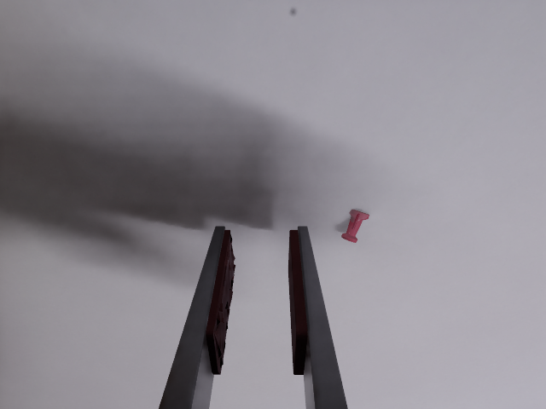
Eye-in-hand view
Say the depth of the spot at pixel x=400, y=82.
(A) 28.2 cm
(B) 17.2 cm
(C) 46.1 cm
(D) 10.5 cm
(D)
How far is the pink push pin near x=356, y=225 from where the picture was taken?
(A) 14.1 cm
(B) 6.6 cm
(A)
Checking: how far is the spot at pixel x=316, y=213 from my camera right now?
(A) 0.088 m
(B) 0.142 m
(B)
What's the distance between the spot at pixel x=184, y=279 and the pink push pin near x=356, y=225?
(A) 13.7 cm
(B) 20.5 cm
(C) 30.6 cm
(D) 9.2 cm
(D)
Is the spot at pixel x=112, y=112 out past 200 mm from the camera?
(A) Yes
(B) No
(B)
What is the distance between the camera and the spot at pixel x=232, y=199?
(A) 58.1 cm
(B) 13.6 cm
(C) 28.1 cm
(B)
